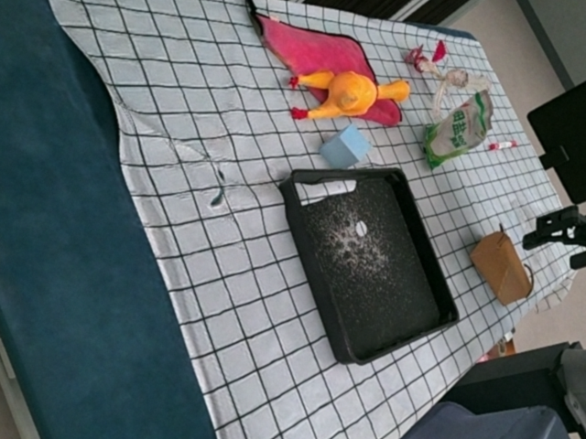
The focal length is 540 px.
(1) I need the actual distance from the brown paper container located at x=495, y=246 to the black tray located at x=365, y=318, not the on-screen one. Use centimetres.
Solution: about 36.7 centimeters
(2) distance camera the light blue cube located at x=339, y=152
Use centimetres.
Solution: about 84.5 centimeters
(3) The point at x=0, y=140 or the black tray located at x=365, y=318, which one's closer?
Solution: the point at x=0, y=140
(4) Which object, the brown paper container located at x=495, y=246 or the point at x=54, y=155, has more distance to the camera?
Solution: the brown paper container located at x=495, y=246
